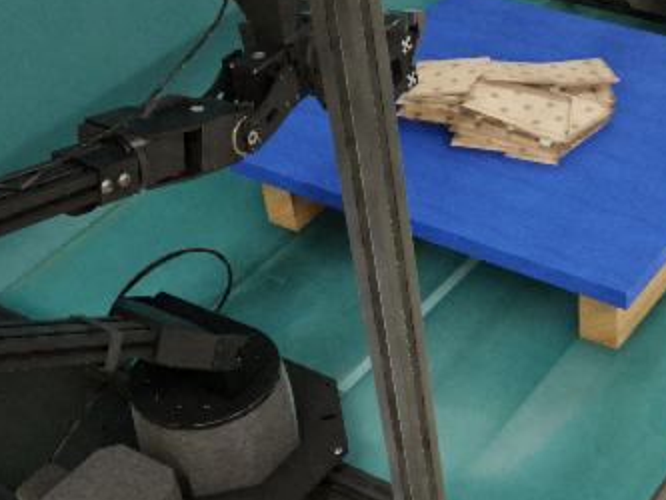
What is the distance between the camera and the spotted cloth located at column 483, row 111? A rough figure will do. Tell me briefly.

Depth: 49 inches.

What's the difference between how far point column 641, row 441 is and how far point column 435, row 455 is from the camera? A rough figure will do. Tell me briefly.

16 inches.

Okay, how far behind point column 287, row 443 does point column 579, row 161 sit? A rough figure will do. Tell me briefly.

Around 8 inches deeper.

What's the range from the camera to point column 555, row 457? A rough figure will do. Tell me briefly.

The camera is 41 inches from point column 555, row 457.

Point column 289, row 219 — depth? A rough figure will do. Tell me briefly.

About 53 inches.

